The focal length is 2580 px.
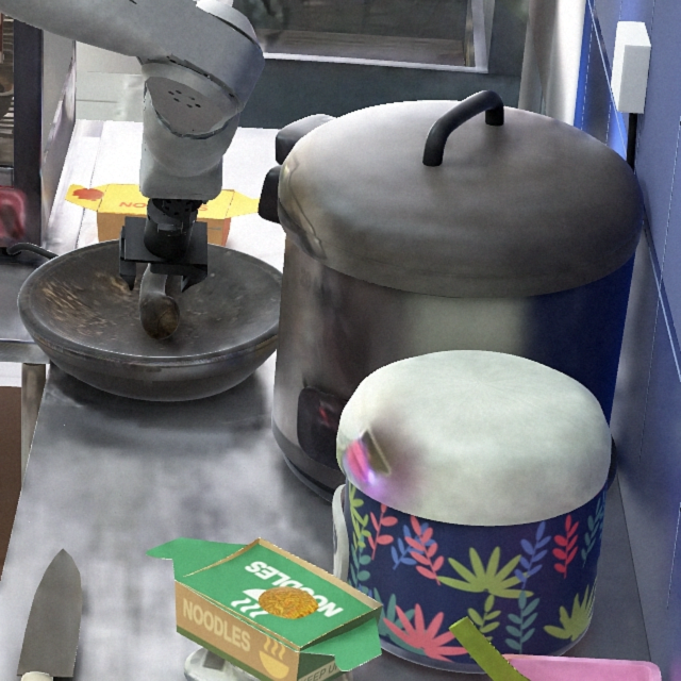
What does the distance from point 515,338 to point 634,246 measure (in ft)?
0.62

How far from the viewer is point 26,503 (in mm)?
2928

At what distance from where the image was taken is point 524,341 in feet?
9.23

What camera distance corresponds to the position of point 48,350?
10.322ft

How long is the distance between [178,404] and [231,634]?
0.63 metres

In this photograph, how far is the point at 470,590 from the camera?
102.66 inches

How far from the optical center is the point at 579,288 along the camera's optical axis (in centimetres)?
281.9

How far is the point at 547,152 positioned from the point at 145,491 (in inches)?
23.63

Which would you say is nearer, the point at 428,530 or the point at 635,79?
the point at 428,530

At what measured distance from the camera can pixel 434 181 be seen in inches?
110.93

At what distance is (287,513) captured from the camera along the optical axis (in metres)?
2.94

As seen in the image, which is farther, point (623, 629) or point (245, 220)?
point (245, 220)

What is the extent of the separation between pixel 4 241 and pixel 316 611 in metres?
1.08

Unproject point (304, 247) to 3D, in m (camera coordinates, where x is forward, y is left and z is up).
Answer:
(2.848, 0.039, 0.103)

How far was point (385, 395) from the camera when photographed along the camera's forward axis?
104.03 inches

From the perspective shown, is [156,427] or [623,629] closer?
[623,629]

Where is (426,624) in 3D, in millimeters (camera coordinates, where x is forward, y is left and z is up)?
(2637, -87, -289)

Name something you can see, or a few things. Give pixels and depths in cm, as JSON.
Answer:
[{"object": "large white handled knife", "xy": [39, 651], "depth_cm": 263.5}, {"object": "stone pestle", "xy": [163, 326], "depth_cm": 322.7}]
